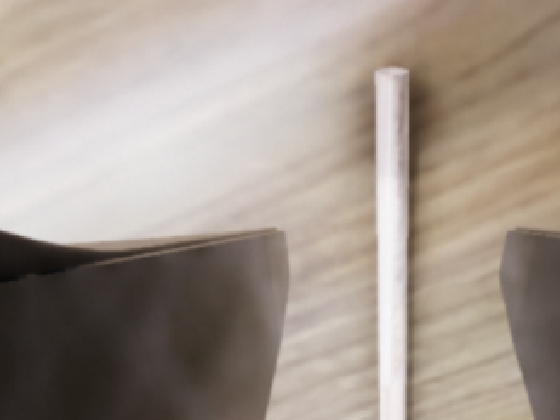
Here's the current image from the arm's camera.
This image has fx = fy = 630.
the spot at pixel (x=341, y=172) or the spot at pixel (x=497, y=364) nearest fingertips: The spot at pixel (x=341, y=172).
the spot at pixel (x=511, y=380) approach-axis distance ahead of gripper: 1 centimeter.
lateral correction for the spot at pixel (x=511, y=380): Right: 3 centimeters.
